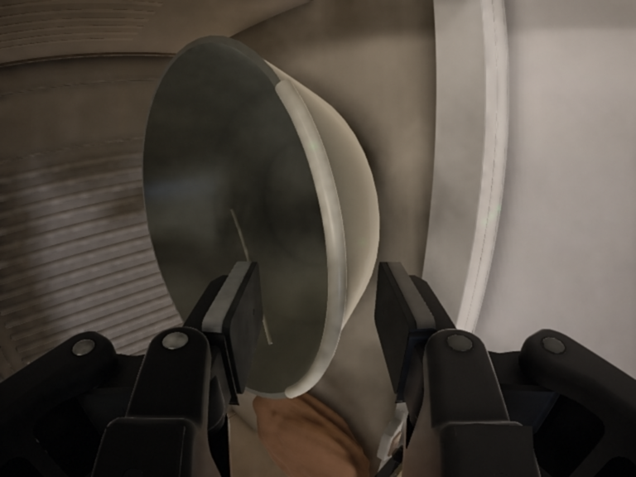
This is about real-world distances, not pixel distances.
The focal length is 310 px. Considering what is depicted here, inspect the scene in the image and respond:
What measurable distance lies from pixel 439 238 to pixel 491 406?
0.07 m

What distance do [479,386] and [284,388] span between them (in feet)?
0.34

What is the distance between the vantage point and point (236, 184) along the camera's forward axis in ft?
0.70

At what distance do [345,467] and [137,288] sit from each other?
24.8cm

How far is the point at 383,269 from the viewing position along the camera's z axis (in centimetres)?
8.7

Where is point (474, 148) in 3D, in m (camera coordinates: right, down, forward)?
(0.048, -0.028, 0.084)

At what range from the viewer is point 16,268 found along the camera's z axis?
0.17 meters

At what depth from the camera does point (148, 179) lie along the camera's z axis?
189 mm

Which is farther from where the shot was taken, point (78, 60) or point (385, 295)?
point (78, 60)

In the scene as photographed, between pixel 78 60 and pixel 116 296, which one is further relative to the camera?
pixel 116 296

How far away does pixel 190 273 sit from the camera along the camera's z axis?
8.19 inches

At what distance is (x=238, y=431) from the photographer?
362 mm

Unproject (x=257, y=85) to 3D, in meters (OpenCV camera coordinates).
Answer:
(-0.032, -0.081, 0.148)

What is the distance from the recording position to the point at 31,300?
0.609ft

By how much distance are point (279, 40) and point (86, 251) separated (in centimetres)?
23.6

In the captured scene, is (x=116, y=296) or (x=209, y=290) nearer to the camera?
(x=209, y=290)

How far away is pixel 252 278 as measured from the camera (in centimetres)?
8.3
